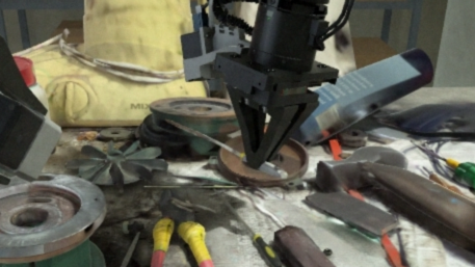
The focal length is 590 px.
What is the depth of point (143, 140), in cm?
72.8
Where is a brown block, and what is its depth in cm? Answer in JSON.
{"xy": [297, 241], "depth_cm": 54.0}
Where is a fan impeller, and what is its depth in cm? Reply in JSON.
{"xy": [125, 172], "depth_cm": 66.8}
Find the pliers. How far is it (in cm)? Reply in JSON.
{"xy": [184, 232], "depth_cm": 54.9}
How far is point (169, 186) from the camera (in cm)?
65.4
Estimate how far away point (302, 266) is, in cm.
50.8
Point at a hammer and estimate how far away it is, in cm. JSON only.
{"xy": [353, 174], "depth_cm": 64.3}
